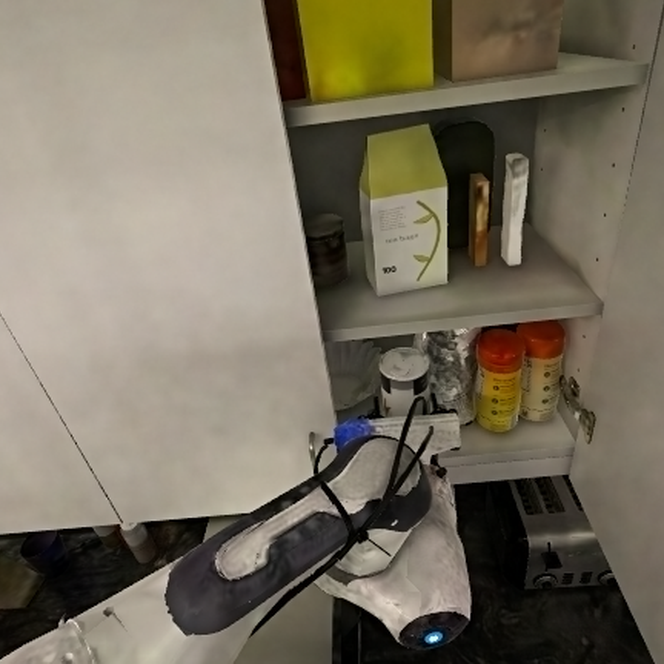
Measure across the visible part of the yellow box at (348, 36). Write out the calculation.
Physical span ≈ 13.3 cm
Endpoints: (302, 43), (431, 25)
Span in the image = √((431 − 302)² + (43 − 25)²) = 130 px
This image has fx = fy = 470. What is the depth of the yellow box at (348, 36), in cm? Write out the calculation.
Distance from the camera = focal length × physical span ÷ span in the image = 470 × 13.3 ÷ 130 = 48.1 cm
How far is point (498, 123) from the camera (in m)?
0.787
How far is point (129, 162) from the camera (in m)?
0.495
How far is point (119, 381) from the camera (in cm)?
64.9
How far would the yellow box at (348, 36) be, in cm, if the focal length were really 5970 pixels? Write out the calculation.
Distance from the camera = focal length × physical span ÷ span in the image = 5970 × 13.3 ÷ 130 = 610.8 cm
